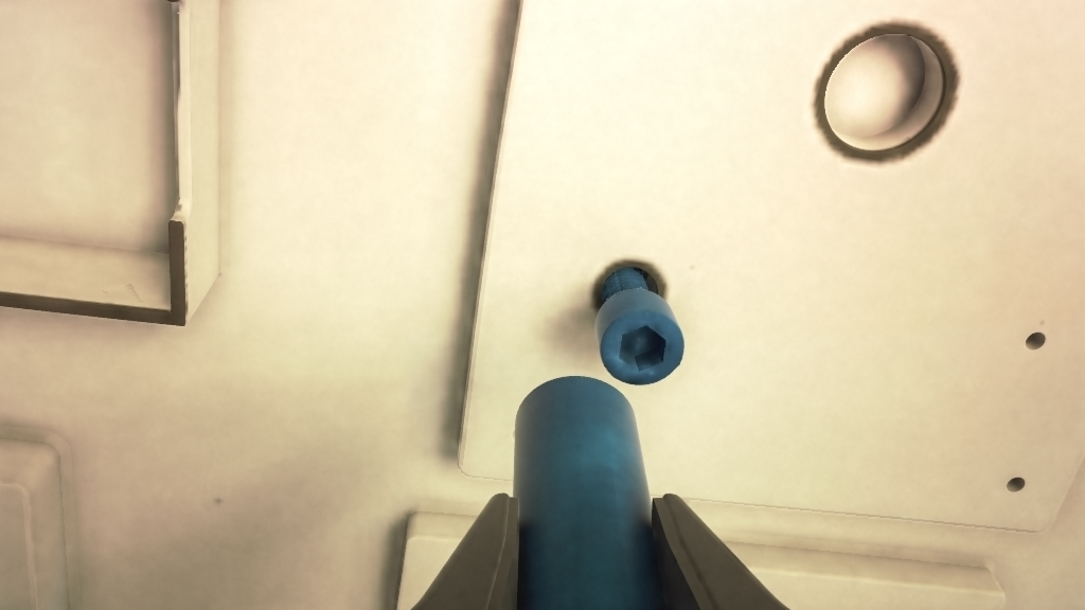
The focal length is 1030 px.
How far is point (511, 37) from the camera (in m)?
0.16
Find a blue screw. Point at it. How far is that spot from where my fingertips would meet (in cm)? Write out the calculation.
Where the fingertips would meet: pixel (592, 549), depth ≈ 11.0 cm
Blue screw: pixel (625, 329), depth ≈ 14.8 cm
Forward = object depth - fingertip depth = 14.8 - 11.0 = 3.8 cm
Right of the fingertips ≈ 0.7 cm
Down from the fingertips ≈ -2.3 cm
Distance = √(forward² + right² + down²) = √(3.8² + 0.7² + (-2.3)²) = 4.5 cm
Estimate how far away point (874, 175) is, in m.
0.16
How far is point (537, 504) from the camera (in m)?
0.11
